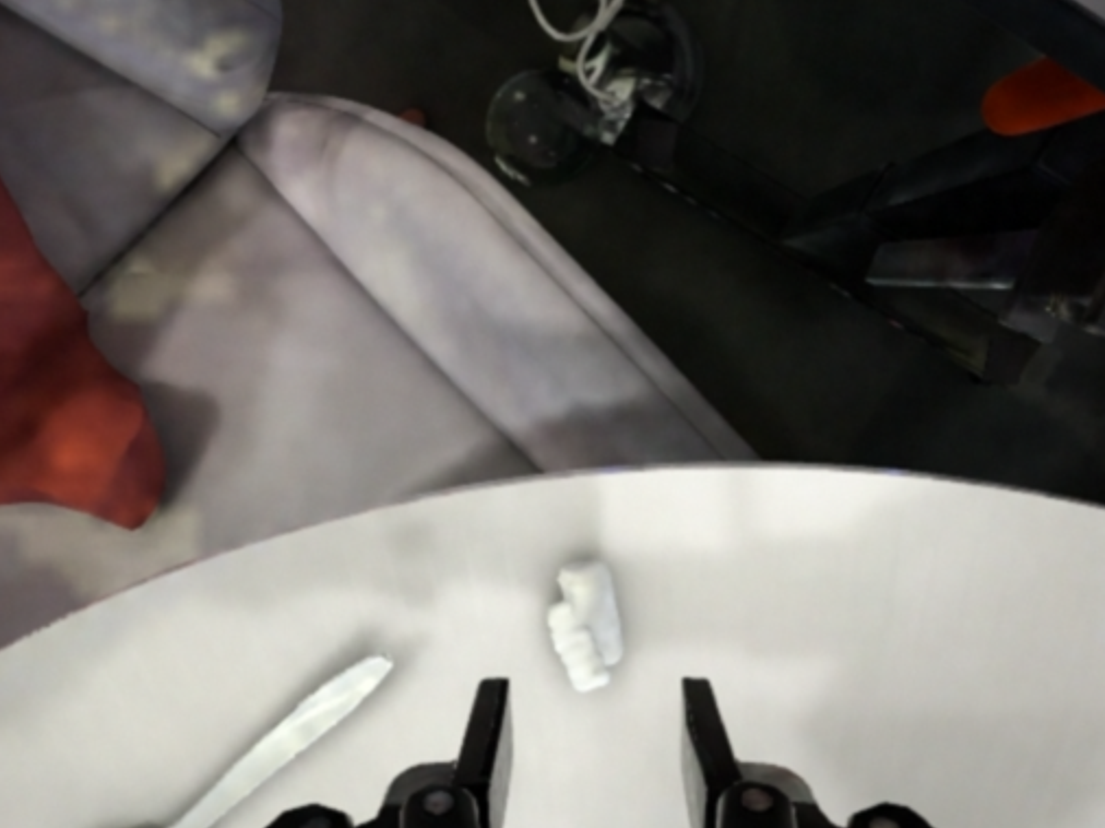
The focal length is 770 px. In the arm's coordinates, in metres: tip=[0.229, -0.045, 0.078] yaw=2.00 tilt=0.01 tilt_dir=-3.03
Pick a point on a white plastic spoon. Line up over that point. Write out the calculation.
White plastic spoon: at (315, 717)
Where the gripper would land: (590, 622)
Gap right in the picture ≈ -0.079 m
Gap up in the picture ≈ -0.030 m
Picture right, in the arm's axes = (cos(yaw), sin(yaw)) = (cos(2.00), sin(2.00)) = (-0.416, 0.909)
Picture up, in the arm's axes = (-sin(yaw), cos(yaw)) = (-0.909, -0.416)
Move = gap right * picture right + gap up * picture up = -0.079 * (-0.416, 0.909) + (-0.030) * (-0.909, -0.416) = (0.060, -0.059) m
New position = tip + move = (0.229, -0.045) + (0.060, -0.059) = (0.289, -0.104) m
Length of the move = sqrt(0.060^2 + (-0.059)^2) = 0.084 m
Already lined up (within 0.02 m)? 0.084 >= 0.02, so no
